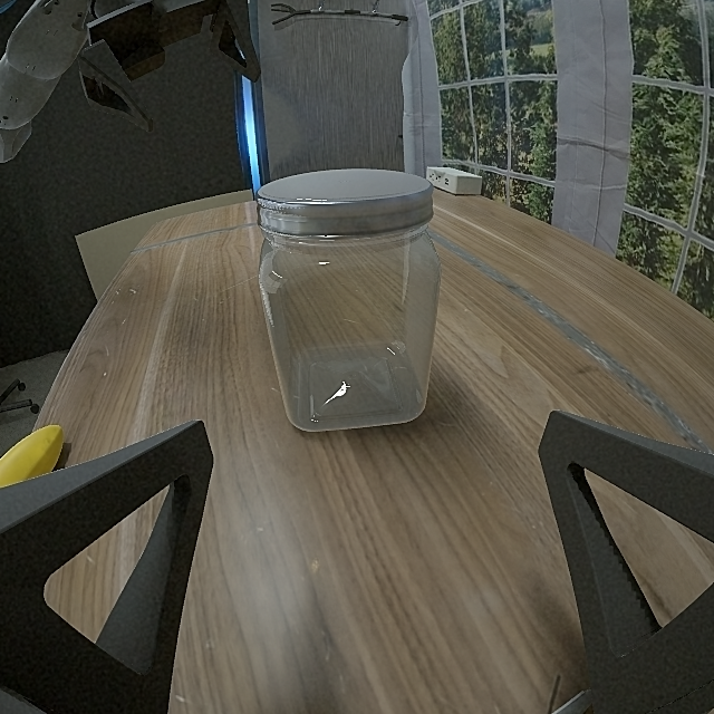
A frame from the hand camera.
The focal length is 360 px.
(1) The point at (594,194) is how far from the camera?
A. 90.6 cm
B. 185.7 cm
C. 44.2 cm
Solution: C. 44.2 cm
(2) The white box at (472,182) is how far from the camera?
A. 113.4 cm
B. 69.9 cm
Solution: B. 69.9 cm
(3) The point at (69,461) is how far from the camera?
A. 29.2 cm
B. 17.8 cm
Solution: B. 17.8 cm
